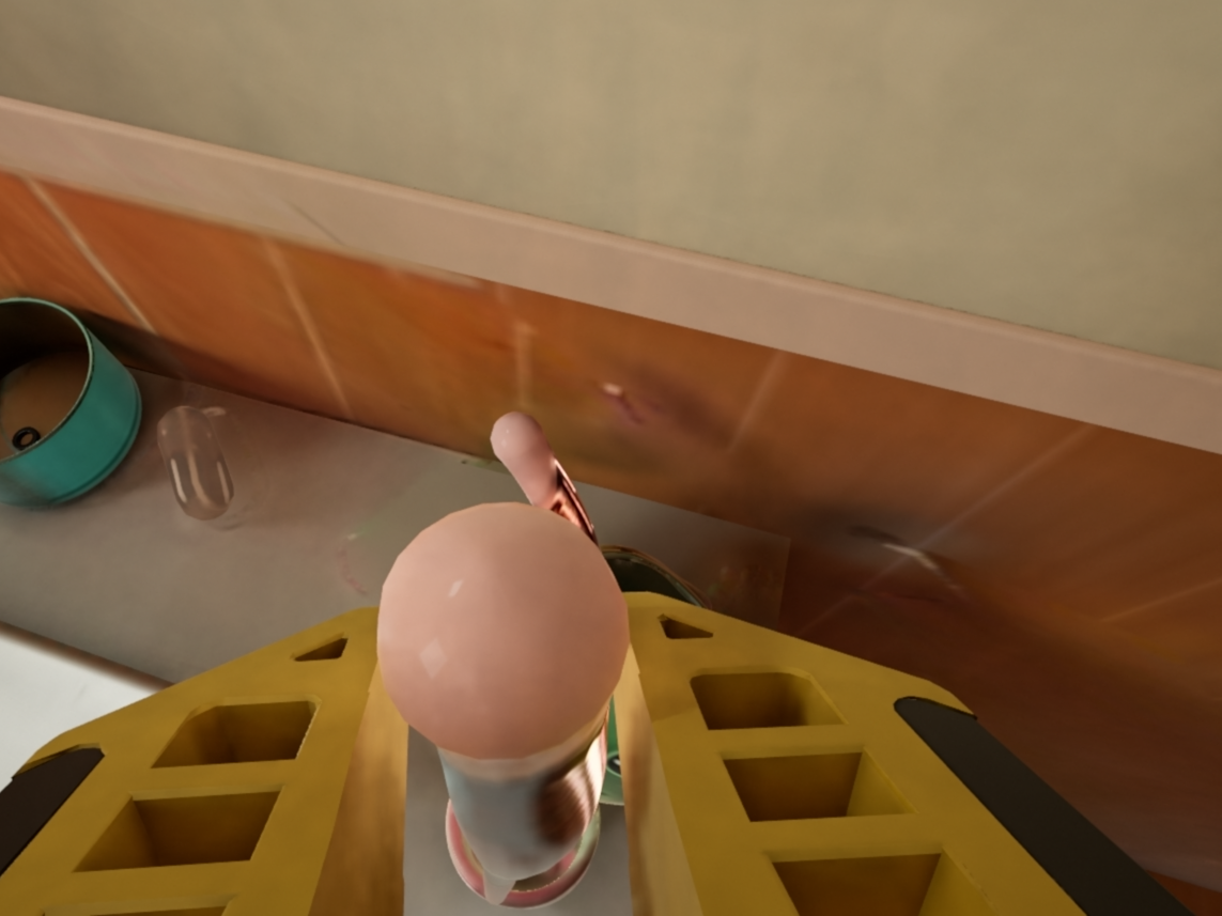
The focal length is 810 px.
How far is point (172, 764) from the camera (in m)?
0.065
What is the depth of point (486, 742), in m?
0.062
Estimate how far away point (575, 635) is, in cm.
6.2
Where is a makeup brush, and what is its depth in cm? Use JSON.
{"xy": [548, 610], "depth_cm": 6.1}
